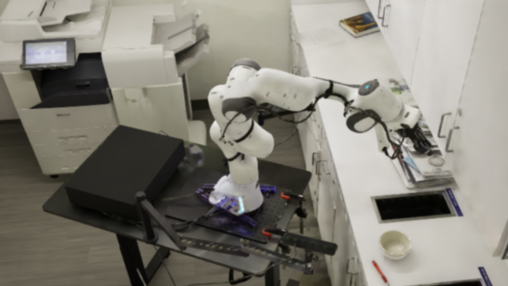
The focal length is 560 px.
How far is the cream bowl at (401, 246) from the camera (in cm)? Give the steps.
True span ~ 12.9 cm
Edge pixels: (380, 237), (408, 251)
Span in pixels = sqrt((408 - 380)**2 + (251 - 237)**2) = 31 px
Distance = focal length * true span / span in pixels = 560 * 12.9 / 31 = 233.0 cm
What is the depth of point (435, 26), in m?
1.973
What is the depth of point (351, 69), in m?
3.312
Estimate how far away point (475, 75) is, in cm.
167.8
